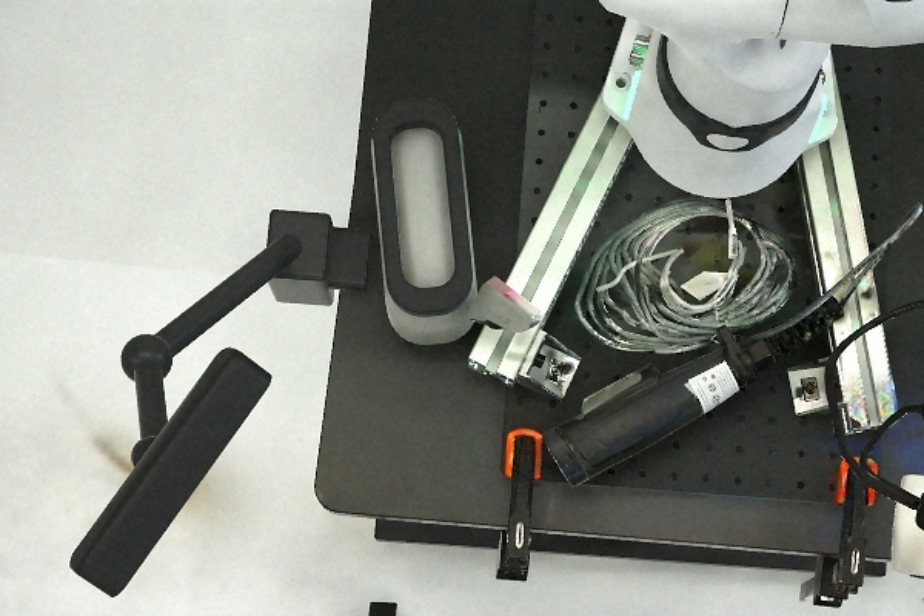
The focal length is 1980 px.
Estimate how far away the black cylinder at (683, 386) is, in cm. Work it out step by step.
Real span ≈ 25.3 cm
Edge pixels: (553, 457), (839, 303)
Span in pixels = √((839 − 553)² + (457 − 303)²) = 325 px
Depth = focal length × real span ÷ span in pixels = 1980 × 25.3 ÷ 325 = 154.1 cm
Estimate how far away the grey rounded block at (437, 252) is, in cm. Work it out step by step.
Real span ≈ 17.7 cm
Edge pixels: (377, 117), (470, 327)
Span in pixels = √((470 − 377)² + (327 − 117)²) = 230 px
Depth = focal length × real span ÷ span in pixels = 1980 × 17.7 ÷ 230 = 152.4 cm
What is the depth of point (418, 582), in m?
2.270
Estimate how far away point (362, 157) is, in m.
1.634
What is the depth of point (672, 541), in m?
1.576
